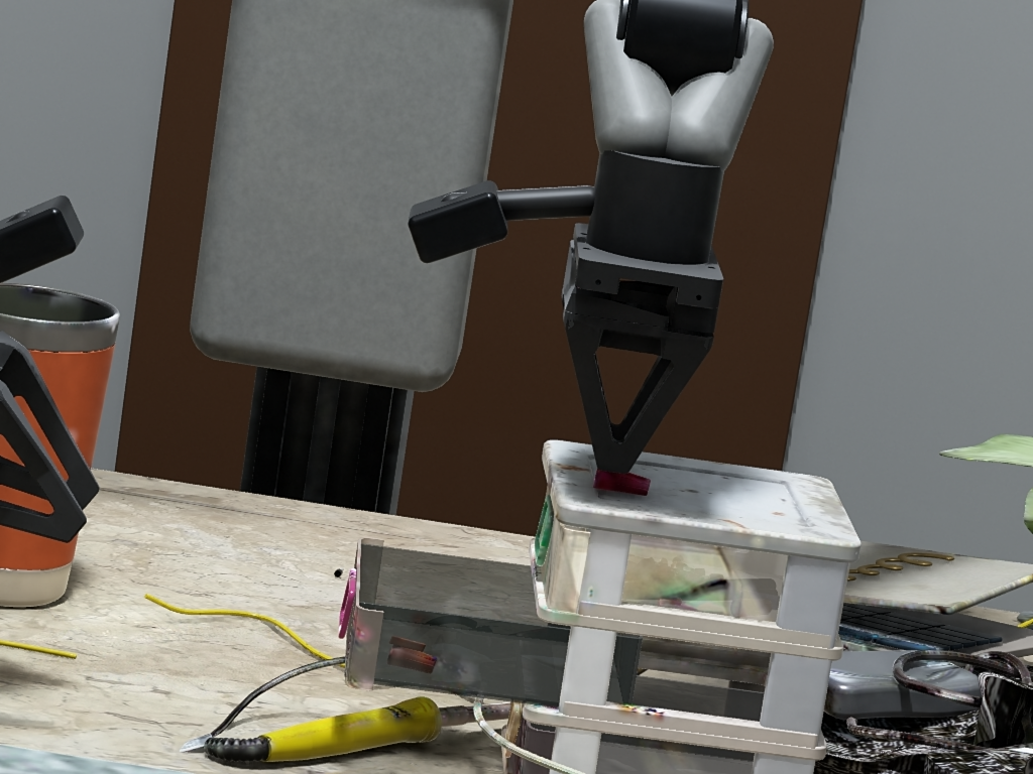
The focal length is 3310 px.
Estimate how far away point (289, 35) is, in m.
2.022
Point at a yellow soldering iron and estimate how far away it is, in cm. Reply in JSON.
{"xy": [335, 739], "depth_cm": 156.7}
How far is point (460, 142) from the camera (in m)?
2.031
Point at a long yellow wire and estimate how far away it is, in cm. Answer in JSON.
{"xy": [169, 608], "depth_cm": 174.5}
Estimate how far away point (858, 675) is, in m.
1.699
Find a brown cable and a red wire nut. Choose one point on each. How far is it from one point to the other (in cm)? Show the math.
Brown cable: at (895, 737), depth ≈ 161.9 cm
Red wire nut: at (624, 481), depth ≈ 152.8 cm
Offset in the image plane ≈ 18.6 cm
Depth offset = 161.9 − 152.8 = 9.1 cm
Distance = √(offset in the image plane² + depth offset²) = √(18.6² + 9.1²) = 20.7 cm
